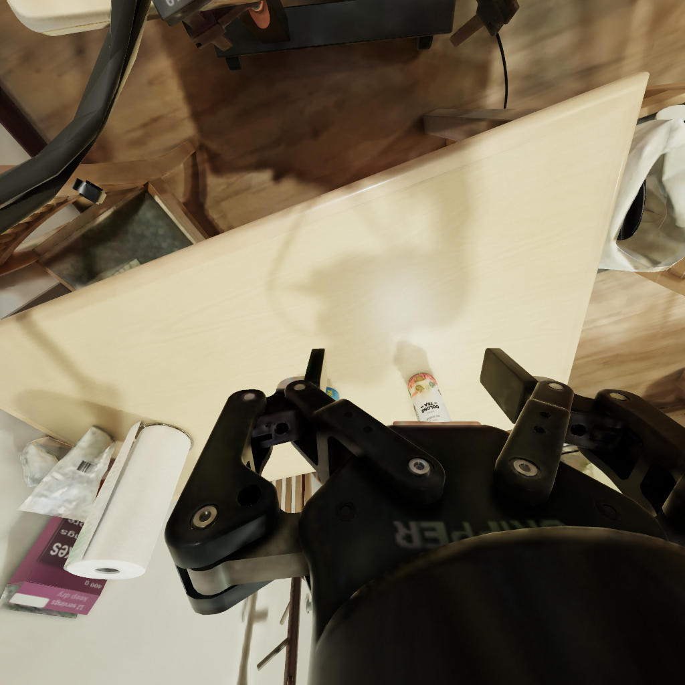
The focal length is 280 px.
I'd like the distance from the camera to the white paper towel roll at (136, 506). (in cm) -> About 58.4 cm.
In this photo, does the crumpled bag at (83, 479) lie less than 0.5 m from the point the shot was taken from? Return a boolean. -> false
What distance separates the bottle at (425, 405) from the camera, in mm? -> Approximately 585 mm.
